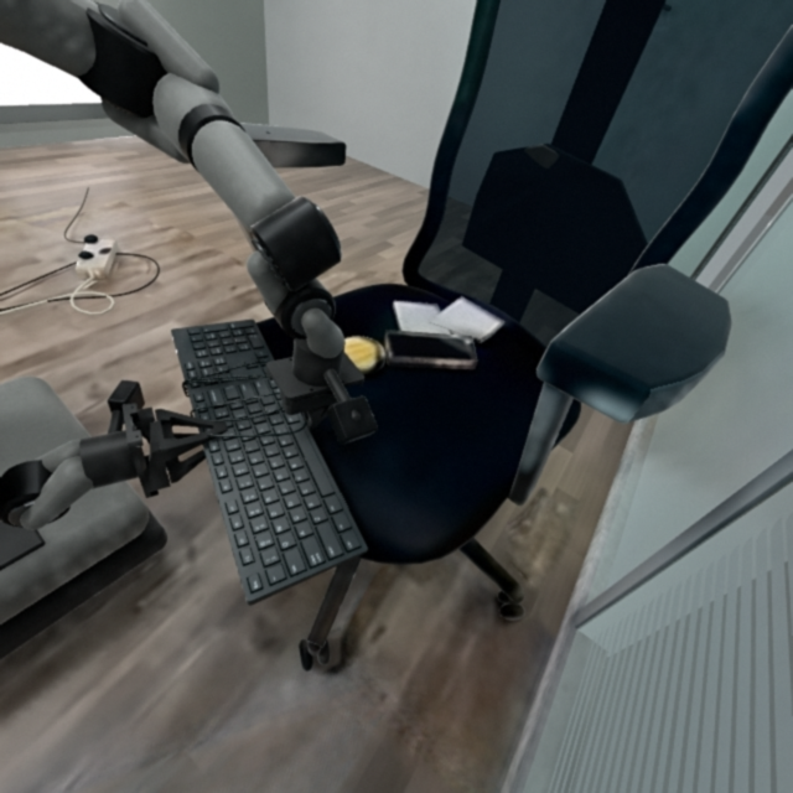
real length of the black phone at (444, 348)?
161 mm
